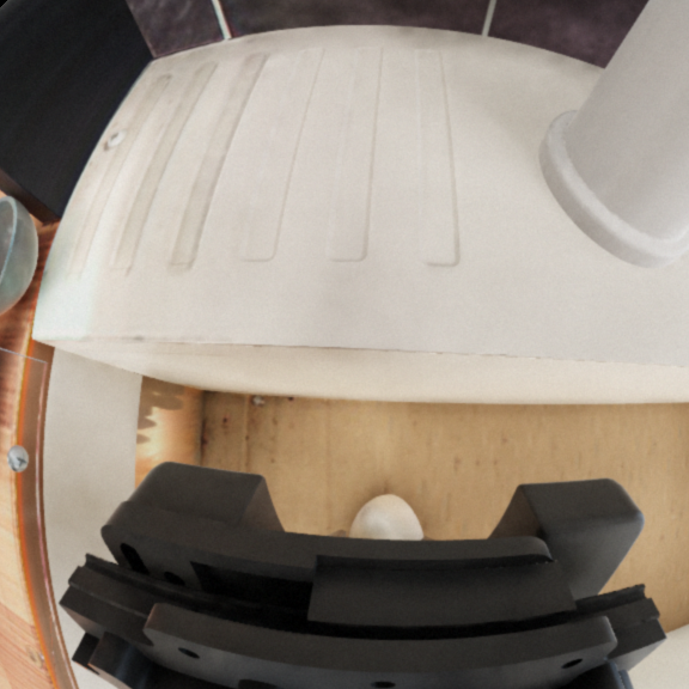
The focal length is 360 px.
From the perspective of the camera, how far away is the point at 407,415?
16.2 cm

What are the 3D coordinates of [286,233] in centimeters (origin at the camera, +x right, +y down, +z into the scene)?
(-1.2, -2.3, 7.3)

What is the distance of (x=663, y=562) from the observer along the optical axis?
0.379ft

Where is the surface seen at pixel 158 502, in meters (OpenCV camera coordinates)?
(-0.027, 0.021, 0.042)

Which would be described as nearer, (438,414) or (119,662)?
(119,662)

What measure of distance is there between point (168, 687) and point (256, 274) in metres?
0.072

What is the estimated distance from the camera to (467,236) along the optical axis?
2.72 inches

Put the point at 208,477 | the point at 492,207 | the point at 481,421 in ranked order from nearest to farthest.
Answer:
the point at 208,477
the point at 492,207
the point at 481,421

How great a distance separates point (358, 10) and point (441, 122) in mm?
64

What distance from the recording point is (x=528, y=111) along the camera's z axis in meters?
0.078

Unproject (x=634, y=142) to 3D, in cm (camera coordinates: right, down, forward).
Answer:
(5.3, -4.0, 4.5)

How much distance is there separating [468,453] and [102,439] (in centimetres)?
15.3

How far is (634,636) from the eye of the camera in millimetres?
23

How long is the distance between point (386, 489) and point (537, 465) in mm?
73

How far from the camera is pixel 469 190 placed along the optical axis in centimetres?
7.2

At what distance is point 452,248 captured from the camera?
69 millimetres

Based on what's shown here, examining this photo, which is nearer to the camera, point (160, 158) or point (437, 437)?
point (160, 158)

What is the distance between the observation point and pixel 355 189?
2.94 inches

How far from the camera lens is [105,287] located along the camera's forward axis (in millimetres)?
75

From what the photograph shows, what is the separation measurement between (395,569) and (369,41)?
138 millimetres

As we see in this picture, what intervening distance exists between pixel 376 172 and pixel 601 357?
0.063 metres

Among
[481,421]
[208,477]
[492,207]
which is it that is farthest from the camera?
[481,421]

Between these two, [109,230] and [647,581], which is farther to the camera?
[647,581]
